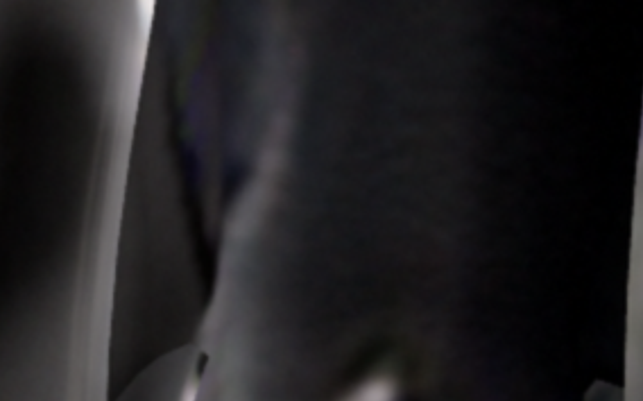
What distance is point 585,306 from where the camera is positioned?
190 mm

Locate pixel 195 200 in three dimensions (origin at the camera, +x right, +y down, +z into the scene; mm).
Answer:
(-16, 0, 174)

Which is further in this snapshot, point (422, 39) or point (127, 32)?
point (422, 39)

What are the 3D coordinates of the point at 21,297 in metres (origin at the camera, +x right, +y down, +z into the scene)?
(-0.018, 0.006, 0.082)

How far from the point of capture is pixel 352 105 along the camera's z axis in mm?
174

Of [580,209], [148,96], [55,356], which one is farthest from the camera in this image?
[580,209]

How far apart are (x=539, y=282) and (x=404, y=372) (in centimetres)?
2.3

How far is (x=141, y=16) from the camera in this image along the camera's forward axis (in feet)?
0.329

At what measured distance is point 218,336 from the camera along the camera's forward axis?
0.616ft

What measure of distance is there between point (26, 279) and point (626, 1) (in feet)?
0.346

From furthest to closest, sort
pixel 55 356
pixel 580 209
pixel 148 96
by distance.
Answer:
pixel 580 209, pixel 148 96, pixel 55 356

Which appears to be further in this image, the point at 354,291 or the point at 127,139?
the point at 354,291

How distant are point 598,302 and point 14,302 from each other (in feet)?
0.391

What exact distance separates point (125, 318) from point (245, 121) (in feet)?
0.096

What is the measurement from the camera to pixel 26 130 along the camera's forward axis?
0.286ft

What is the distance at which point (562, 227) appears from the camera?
0.184m

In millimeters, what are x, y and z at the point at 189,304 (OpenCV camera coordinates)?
(-17, 14, 179)

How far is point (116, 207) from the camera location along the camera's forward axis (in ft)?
0.302

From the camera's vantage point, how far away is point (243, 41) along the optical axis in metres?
0.170

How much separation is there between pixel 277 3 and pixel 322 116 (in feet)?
0.052

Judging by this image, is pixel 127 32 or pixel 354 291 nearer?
pixel 127 32

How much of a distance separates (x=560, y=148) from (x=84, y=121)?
99 mm

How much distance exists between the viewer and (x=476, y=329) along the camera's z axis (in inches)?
7.52
